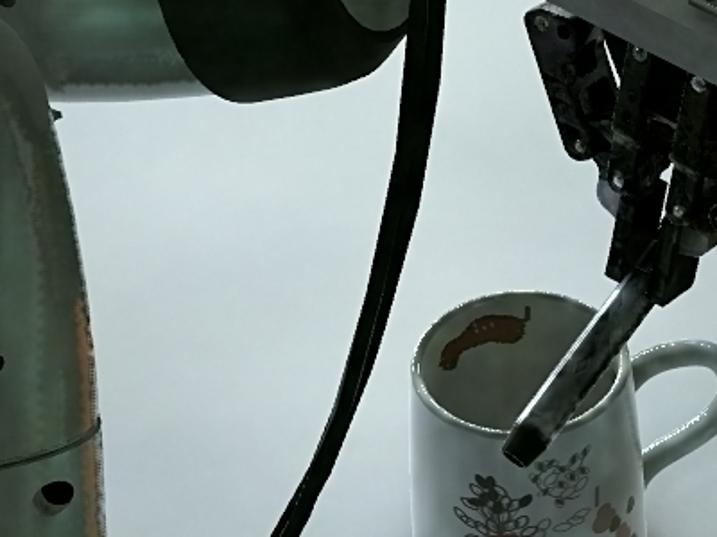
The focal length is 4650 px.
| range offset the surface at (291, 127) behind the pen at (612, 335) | 42 cm |
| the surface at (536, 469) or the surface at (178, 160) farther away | The surface at (178, 160) |
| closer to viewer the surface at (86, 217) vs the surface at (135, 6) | The surface at (135, 6) |
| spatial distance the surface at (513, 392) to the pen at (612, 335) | 21 cm |
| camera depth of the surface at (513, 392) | 191 cm |
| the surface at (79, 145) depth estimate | 212 cm |
